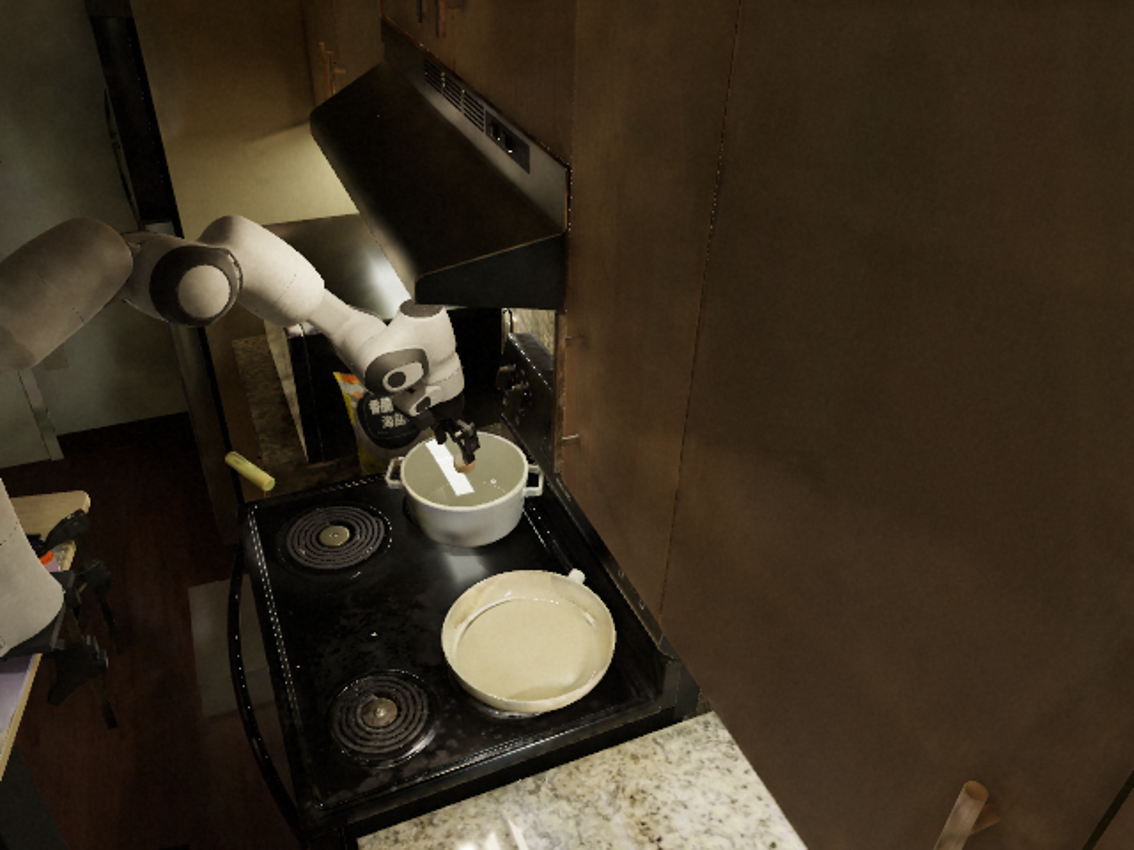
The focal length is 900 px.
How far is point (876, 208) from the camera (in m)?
0.491
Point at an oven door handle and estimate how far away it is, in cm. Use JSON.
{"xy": [257, 751], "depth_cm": 143.4}
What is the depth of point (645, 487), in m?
0.858
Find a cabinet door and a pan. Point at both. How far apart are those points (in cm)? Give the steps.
Cabinet door: at (497, 52), depth ≈ 99.6 cm
Pan: at (539, 649), depth ≈ 151.9 cm
Offset in the image plane ≈ 79.4 cm
Depth offset = 151.9 − 99.6 = 52.3 cm
Distance = √(offset in the image plane² + depth offset²) = √(79.4² + 52.3²) = 95.1 cm
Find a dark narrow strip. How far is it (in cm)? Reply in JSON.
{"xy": [139, 142], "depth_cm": 217.0}
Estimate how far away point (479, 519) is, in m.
1.671
